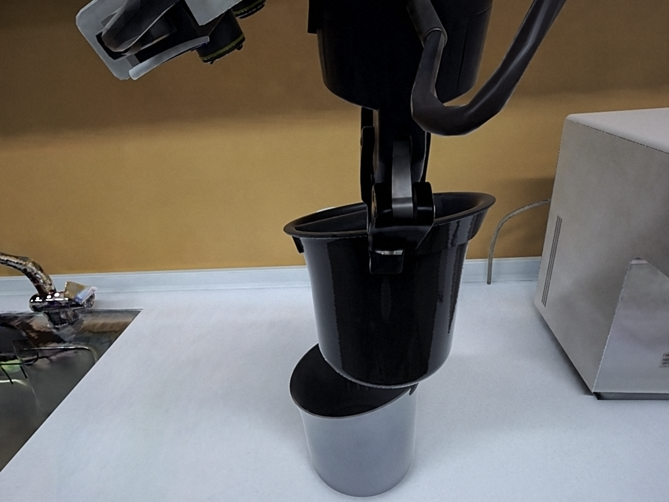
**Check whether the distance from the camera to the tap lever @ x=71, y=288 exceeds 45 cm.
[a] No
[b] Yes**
[b] Yes

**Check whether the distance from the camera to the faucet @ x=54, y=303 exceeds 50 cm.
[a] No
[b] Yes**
[b] Yes

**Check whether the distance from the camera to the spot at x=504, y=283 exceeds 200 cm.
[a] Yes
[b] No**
[b] No

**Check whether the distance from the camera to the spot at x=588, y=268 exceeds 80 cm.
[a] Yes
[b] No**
[b] No

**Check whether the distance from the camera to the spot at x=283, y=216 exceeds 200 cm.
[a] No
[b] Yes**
[a] No

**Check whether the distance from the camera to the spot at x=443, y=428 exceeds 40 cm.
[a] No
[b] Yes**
[b] Yes

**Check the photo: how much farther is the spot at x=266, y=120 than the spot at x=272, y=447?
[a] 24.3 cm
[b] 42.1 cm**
[a] 24.3 cm

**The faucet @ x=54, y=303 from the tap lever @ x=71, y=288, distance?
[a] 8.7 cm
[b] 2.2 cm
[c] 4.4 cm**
[a] 8.7 cm

